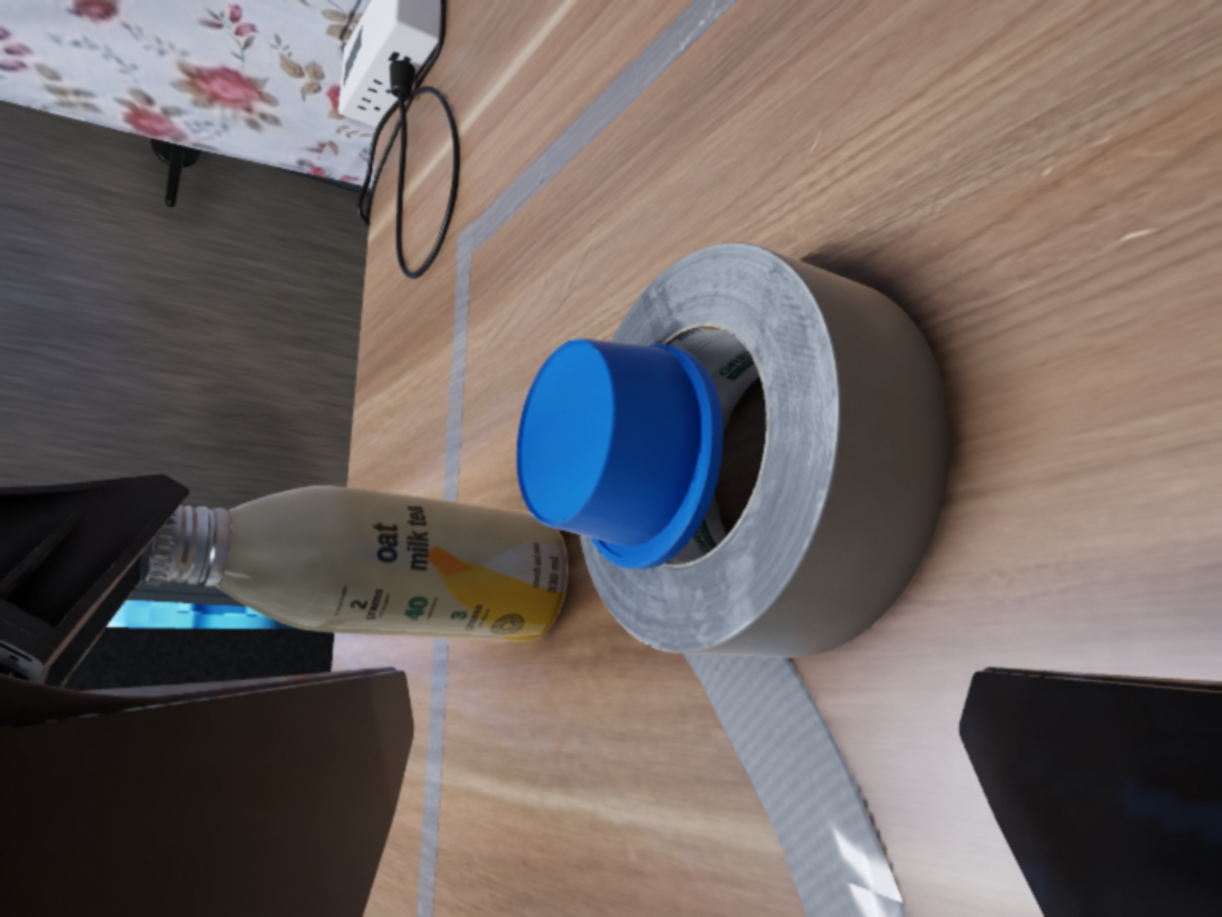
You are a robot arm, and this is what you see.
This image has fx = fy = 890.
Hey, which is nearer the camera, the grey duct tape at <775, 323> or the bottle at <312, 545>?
the grey duct tape
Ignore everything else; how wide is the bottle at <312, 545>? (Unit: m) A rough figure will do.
0.06 m
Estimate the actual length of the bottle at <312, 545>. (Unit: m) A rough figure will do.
0.15 m
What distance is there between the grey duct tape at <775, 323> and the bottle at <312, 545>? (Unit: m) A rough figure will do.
0.22 m
